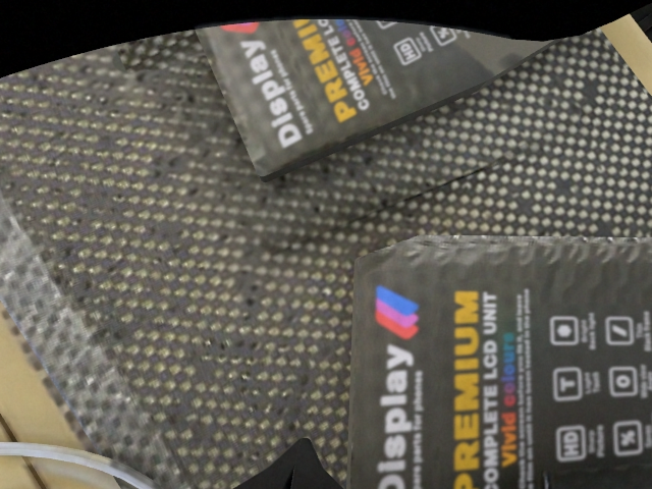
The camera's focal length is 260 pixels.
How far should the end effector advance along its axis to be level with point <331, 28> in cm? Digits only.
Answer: 0.9
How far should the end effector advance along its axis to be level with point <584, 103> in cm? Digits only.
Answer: 2.9
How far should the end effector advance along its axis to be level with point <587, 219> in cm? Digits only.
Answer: 2.8
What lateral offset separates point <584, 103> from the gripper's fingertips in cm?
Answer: right: 14.7
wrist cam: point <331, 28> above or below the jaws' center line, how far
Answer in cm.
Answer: up: 18.2
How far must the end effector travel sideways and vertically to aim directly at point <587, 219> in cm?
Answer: right: 14.2 / up: 9.5
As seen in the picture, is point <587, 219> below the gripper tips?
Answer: no
